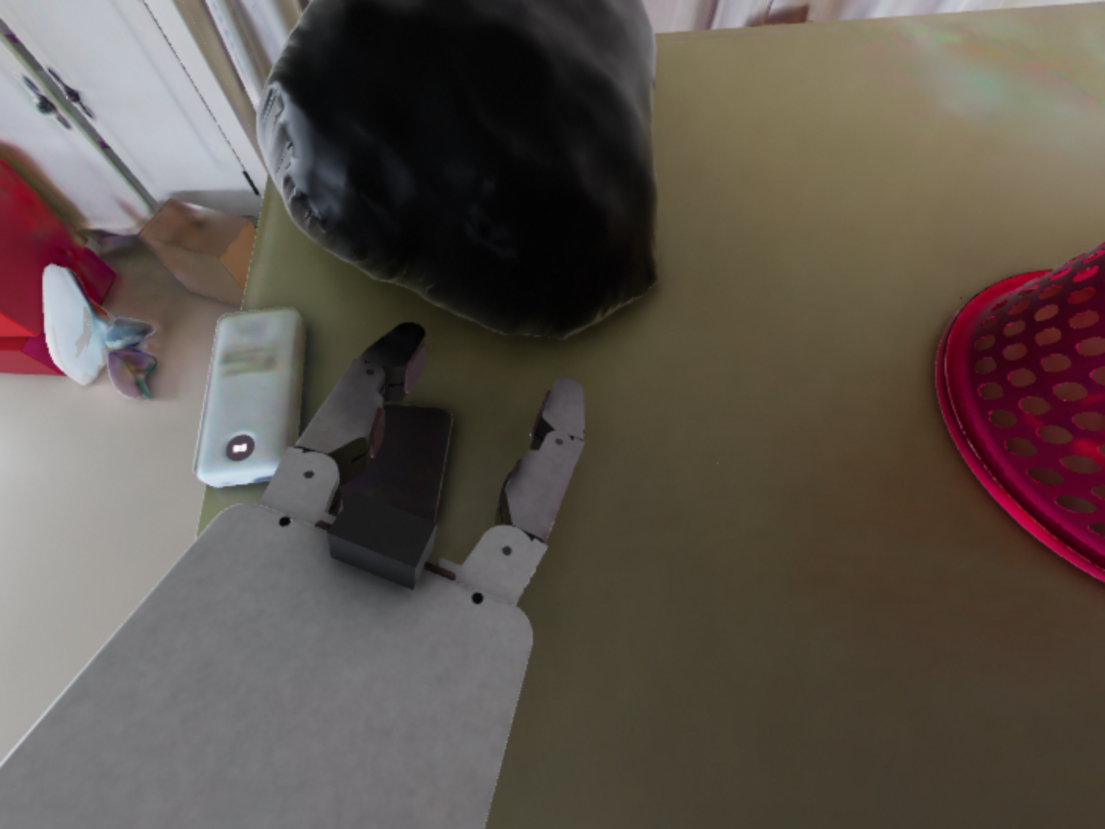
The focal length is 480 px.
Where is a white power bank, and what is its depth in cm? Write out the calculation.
Location: (258, 370)
Edge pixels: (240, 484), (269, 308)
Span in the image = sqrt((269 - 240)^2 + (484 - 308)^2) = 178 px
Physical span ≈ 15.0 cm
Depth = focal length * physical span / span in the image = 480 * 15.0 / 178 = 40.4 cm
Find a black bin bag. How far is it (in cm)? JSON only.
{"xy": [392, 103], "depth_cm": 28.1}
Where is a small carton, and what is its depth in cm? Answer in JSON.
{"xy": [195, 235], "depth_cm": 120.6}
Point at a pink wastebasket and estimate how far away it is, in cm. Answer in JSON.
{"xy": [1008, 486], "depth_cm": 34.5}
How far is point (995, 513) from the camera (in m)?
0.344
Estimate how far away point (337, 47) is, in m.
0.278
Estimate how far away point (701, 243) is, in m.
0.458
